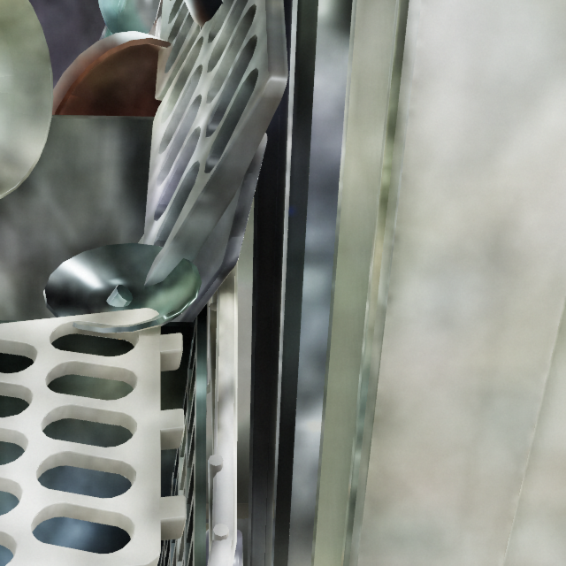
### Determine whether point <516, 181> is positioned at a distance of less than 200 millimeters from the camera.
No.

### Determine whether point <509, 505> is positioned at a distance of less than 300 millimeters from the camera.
No.

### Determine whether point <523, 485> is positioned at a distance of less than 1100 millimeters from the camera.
Yes.

